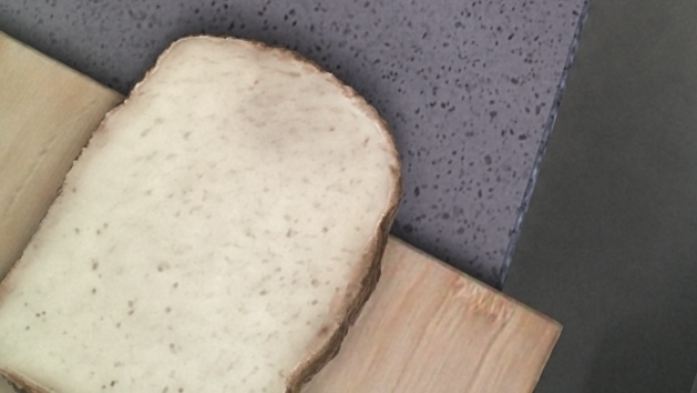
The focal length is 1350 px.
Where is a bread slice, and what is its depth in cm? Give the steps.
Position in the image: (278, 174)
Edge pixels: (70, 166), (341, 346)
Apparent size = √((341 − 70)² + (346 − 166)²) = 325 px
Physical size ≈ 10.6 cm
Distance = focal length × physical size ÷ apparent size = 1350 × 10.6 ÷ 325 = 44.0 cm
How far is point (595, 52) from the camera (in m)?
1.397
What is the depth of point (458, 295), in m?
0.456
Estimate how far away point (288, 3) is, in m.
0.497
